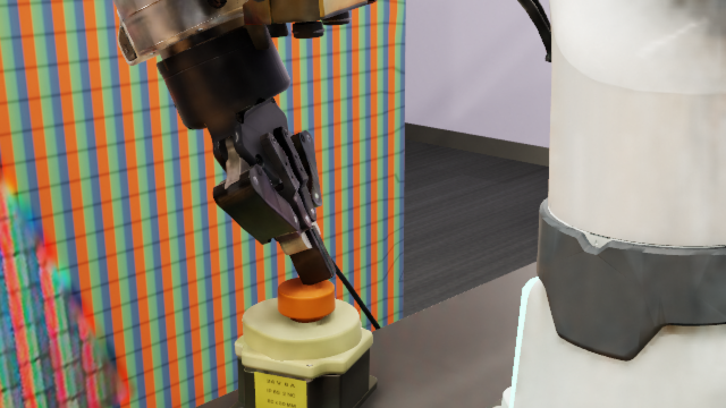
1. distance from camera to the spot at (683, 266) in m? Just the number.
0.40
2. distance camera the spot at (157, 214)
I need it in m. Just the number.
1.23
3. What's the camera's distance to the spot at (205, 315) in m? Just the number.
1.32
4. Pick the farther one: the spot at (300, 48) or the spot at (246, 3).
spot at (300, 48)
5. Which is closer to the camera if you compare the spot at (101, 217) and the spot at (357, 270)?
spot at (101, 217)
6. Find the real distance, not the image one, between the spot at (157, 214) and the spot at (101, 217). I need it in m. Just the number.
0.08
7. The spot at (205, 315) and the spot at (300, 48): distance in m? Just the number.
0.40
